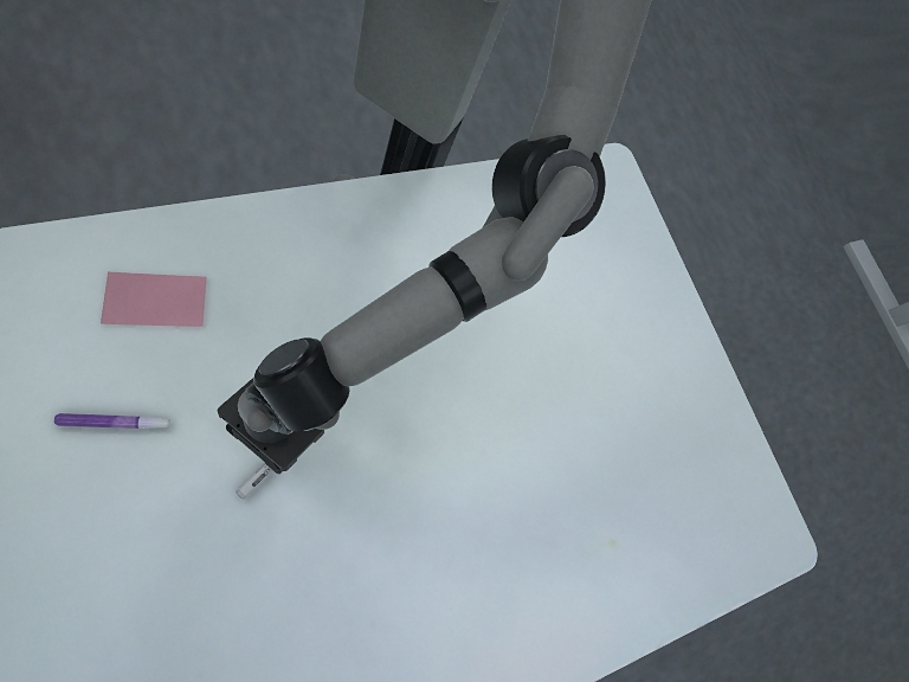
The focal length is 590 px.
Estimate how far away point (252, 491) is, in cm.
74.2
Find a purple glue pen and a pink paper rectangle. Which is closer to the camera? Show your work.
Purple glue pen: at (97, 420), depth ~ 71.8 cm
Pink paper rectangle: at (148, 302), depth ~ 79.3 cm
Compare the depths: 71.8 < 79.3
Answer: purple glue pen
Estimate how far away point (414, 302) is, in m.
0.50
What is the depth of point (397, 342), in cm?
50.1
